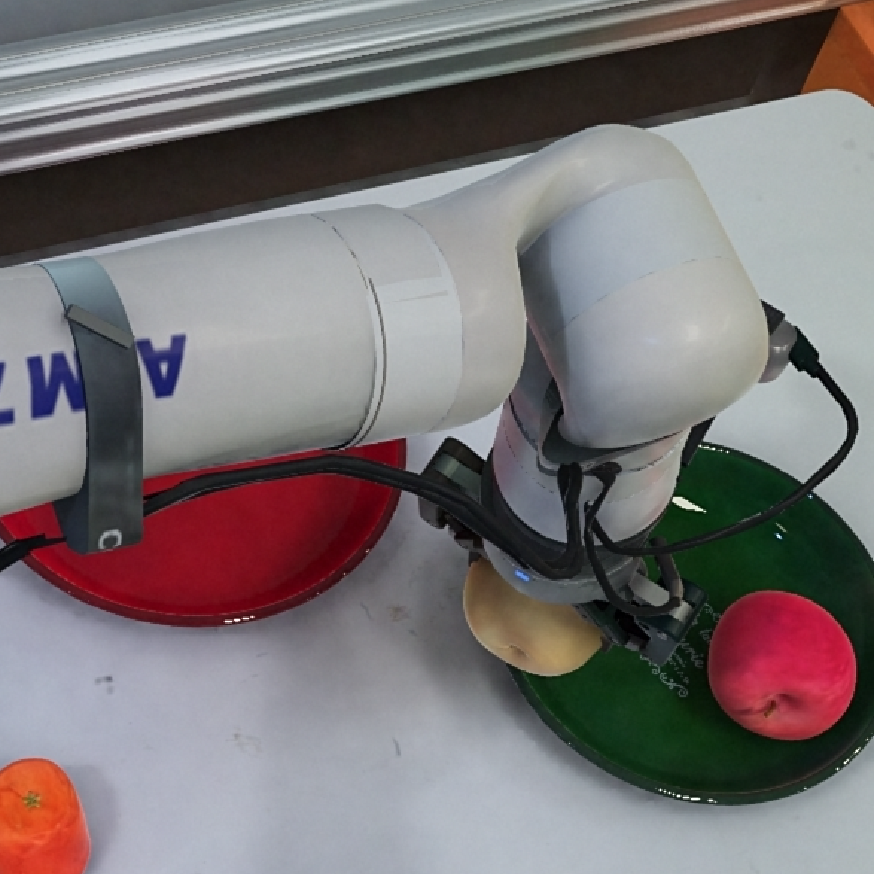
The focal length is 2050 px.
[request] How wide is the red round fruit seen at [795, 681] from the gripper's point of view?
[reply] Roughly 7.5 centimetres.
[request] Give me the depth of the red round fruit seen at [795, 681].
[reply] Roughly 105.1 centimetres.
[request] Estimate the real-world distance between the red round fruit seen at [795, 681] and the orange mandarin seen at [17, 837].
[reply] Roughly 40.1 centimetres.
[request] How far away from the viewer does the orange mandarin sit?
[reply] Roughly 98.2 centimetres.
